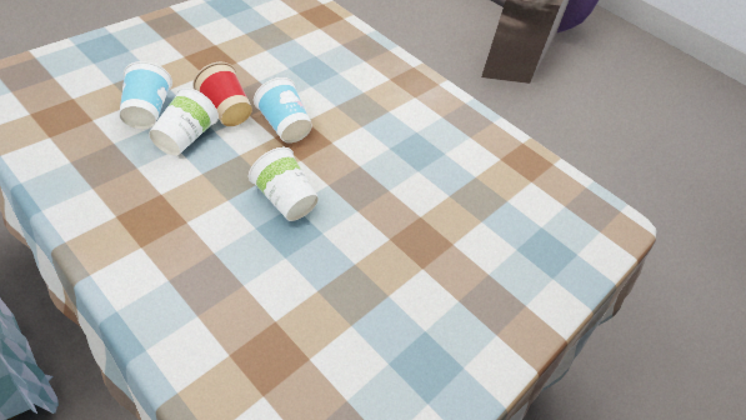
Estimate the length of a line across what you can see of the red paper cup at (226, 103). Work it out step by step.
Physical size: about 10.0 cm
Opposite edges: (207, 65), (237, 124)
Size in pixels = sqrt((237 - 207)^2 + (124 - 65)^2) = 66 px
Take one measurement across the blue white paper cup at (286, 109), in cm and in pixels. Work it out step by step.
Physical size: about 10.1 cm
Opposite edges: (265, 82), (306, 134)
Size in pixels = sqrt((306 - 265)^2 + (134 - 82)^2) = 66 px
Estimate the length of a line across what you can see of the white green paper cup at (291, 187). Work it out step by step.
Physical size: about 10.0 cm
Opposite edges: (262, 156), (312, 208)
Size in pixels = sqrt((312 - 262)^2 + (208 - 156)^2) = 72 px
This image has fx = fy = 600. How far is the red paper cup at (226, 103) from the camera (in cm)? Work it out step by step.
Depth = focal length * physical size / size in pixels = 600 * 10.0 / 66 = 90.9 cm
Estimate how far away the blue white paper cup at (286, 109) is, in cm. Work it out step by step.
Depth = focal length * physical size / size in pixels = 600 * 10.1 / 66 = 91.8 cm
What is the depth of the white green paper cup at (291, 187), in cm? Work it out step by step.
Depth = focal length * physical size / size in pixels = 600 * 10.0 / 72 = 83.3 cm
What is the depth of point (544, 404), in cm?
116.2
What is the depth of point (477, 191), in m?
0.918
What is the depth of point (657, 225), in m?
1.545
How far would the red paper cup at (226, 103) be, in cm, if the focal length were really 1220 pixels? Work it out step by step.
Depth = focal length * physical size / size in pixels = 1220 * 10.0 / 66 = 184.8 cm
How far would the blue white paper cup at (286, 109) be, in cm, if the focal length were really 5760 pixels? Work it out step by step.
Depth = focal length * physical size / size in pixels = 5760 * 10.1 / 66 = 881.5 cm
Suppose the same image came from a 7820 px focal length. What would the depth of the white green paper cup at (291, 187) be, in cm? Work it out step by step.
Depth = focal length * physical size / size in pixels = 7820 * 10.0 / 72 = 1086.1 cm
